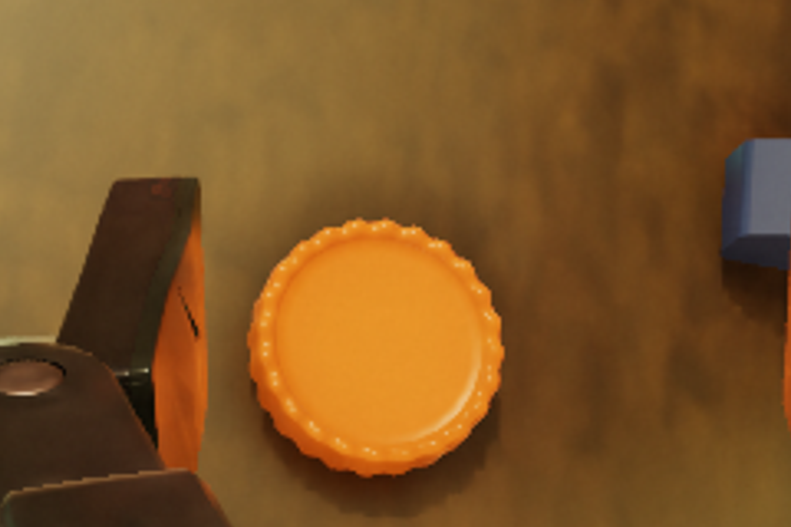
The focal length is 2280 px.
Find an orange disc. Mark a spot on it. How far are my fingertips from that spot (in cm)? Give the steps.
Where the fingertips would meet: at (493, 277), depth ~ 19.2 cm
Orange disc: at (360, 377), depth ~ 28.2 cm
Forward = object depth - fingertip depth = 28.2 - 19.2 = 9.0 cm
Right of the fingertips ~ -1.2 cm
Down from the fingertips ~ 1.9 cm
Straight-line distance = sqrt(forward**2 + right**2 + down**2) = sqrt(9.0**2 + (-1.2)**2 + 1.9**2) = 9.3 cm
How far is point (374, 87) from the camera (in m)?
0.304
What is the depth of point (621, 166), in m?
0.309
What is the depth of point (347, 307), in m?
0.285
